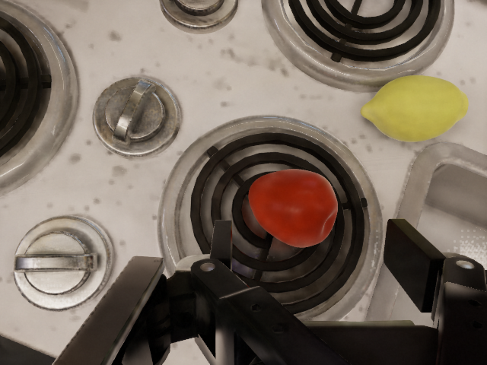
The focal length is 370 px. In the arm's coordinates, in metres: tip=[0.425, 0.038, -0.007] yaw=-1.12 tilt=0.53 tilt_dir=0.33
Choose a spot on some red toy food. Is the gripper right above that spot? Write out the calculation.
Red toy food: at (298, 210)
Where the gripper would land: (302, 230)
Error right in the image ~ -0.002 m
Error up in the image ~ 0.009 m
Image right, in the arm's axes = (cos(yaw), sin(yaw)) = (cos(-1.12), sin(-1.12)) = (0.436, -0.900)
Image up, in the arm's axes = (-sin(yaw), cos(yaw)) = (0.900, 0.436)
Move = error right * image right + error up * image up = -0.002 * (0.436, -0.900) + 0.009 * (0.900, 0.436) = (0.007, 0.006) m
Target = tip + move = (0.425, 0.038) + (0.007, 0.006) = (0.432, 0.044) m
Length of the move = sqrt(0.007**2 + 0.006**2) = 0.009 m
Lined up (within 0.02 m)? 0.009 < 0.02, so yes
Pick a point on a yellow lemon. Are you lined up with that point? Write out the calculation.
Yellow lemon: at (412, 96)
Where the gripper would land: (302, 230)
Error right in the image ~ 0.071 m
Error up in the image ~ 0.077 m
Image right, in the arm's axes = (cos(yaw), sin(yaw)) = (cos(-1.12), sin(-1.12)) = (0.436, -0.900)
Image up, in the arm's axes = (-sin(yaw), cos(yaw)) = (0.900, 0.436)
Move = error right * image right + error up * image up = 0.071 * (0.436, -0.900) + 0.077 * (0.900, 0.436) = (0.100, -0.030) m
Target = tip + move = (0.425, 0.038) + (0.100, -0.030) = (0.525, 0.008) m
Length of the move = sqrt(0.100**2 + (-0.030)**2) = 0.104 m
Lined up (within 0.02 m)? 0.104 >= 0.02, so no
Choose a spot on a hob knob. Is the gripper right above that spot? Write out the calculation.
Hob knob: at (128, 106)
Where the gripper would land: (302, 230)
Error right in the image ~ -0.091 m
Error up in the image ~ 0.074 m
Image right, in the arm's axes = (cos(yaw), sin(yaw)) = (cos(-1.12), sin(-1.12)) = (0.436, -0.900)
Image up, in the arm's axes = (-sin(yaw), cos(yaw)) = (0.900, 0.436)
Move = error right * image right + error up * image up = -0.091 * (0.436, -0.900) + 0.074 * (0.900, 0.436) = (0.027, 0.114) m
Target = tip + move = (0.425, 0.038) + (0.027, 0.114) = (0.452, 0.152) m
Length of the move = sqrt(0.027**2 + 0.114**2) = 0.117 m
Lined up (within 0.02 m)? 0.117 >= 0.02, so no
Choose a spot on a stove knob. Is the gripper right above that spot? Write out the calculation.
Stove knob: at (55, 270)
Where the gripper would land: (302, 230)
Error right in the image ~ -0.124 m
Error up in the image ~ -0.018 m
Image right, in the arm's axes = (cos(yaw), sin(yaw)) = (cos(-1.12), sin(-1.12)) = (0.436, -0.900)
Image up, in the arm's axes = (-sin(yaw), cos(yaw)) = (0.900, 0.436)
Move = error right * image right + error up * image up = -0.124 * (0.436, -0.900) + (-0.018) * (0.900, 0.436) = (-0.070, 0.104) m
Target = tip + move = (0.425, 0.038) + (-0.070, 0.104) = (0.355, 0.142) m
Length of the move = sqrt((-0.070)**2 + 0.104**2) = 0.125 m
Lined up (within 0.02 m)? 0.125 >= 0.02, so no
